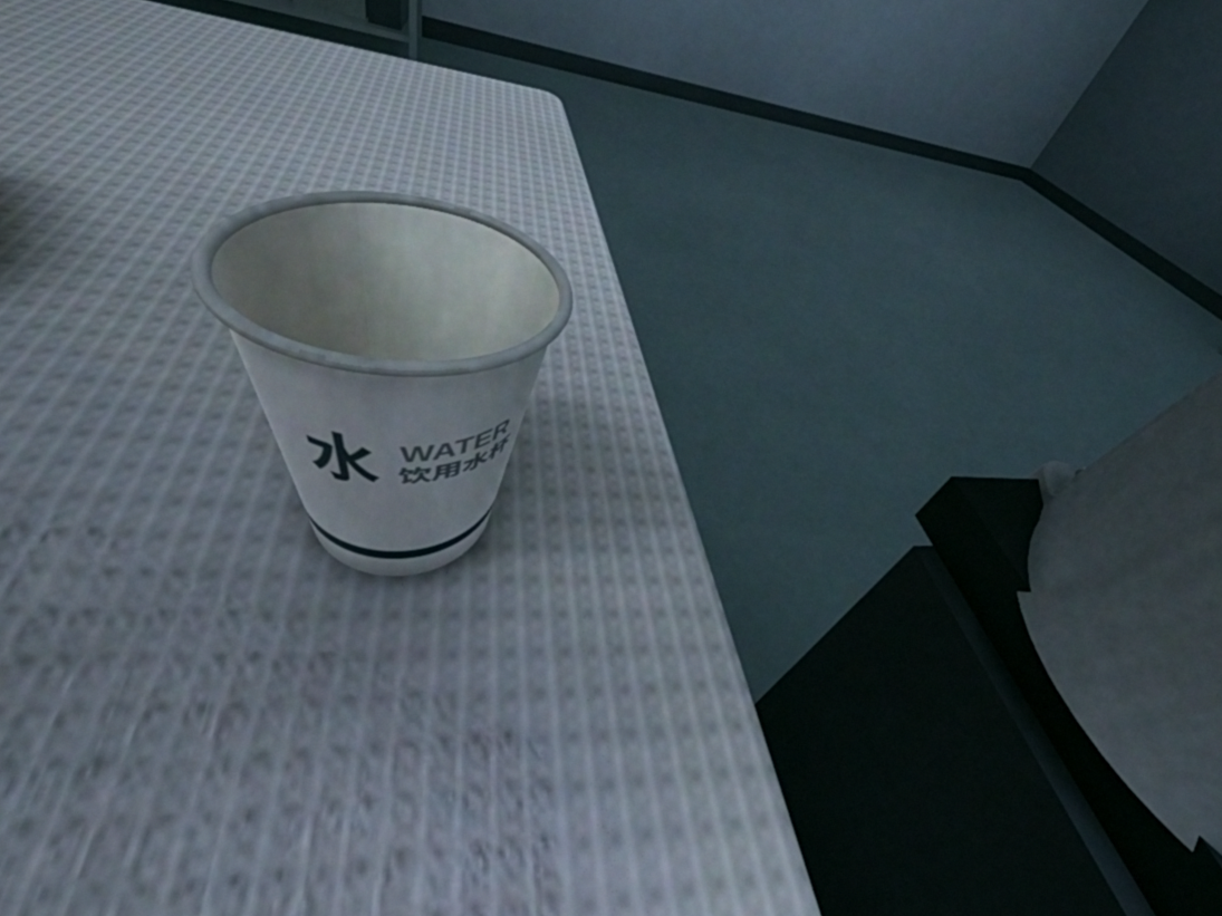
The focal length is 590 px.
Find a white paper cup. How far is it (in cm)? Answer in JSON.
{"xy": [375, 387], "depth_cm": 11.3}
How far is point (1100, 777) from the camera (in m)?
0.176
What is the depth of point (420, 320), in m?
0.174
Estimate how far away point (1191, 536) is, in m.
0.164
